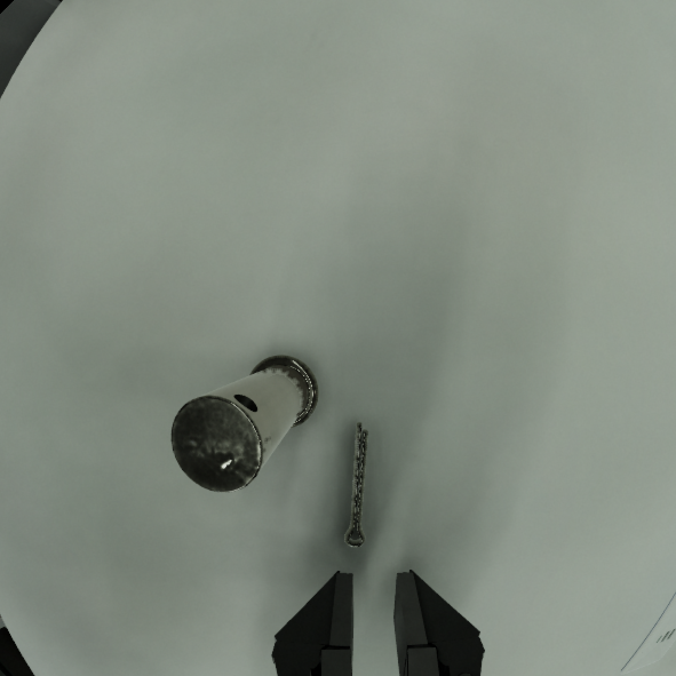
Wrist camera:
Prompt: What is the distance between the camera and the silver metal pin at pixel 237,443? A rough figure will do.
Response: 6 centimeters

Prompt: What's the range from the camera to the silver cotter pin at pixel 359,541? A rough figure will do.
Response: 12 centimeters

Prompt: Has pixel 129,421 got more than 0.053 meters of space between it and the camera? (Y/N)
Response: Y

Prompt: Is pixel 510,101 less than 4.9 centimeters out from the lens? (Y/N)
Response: N

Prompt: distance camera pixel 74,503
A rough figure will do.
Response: 13 centimeters

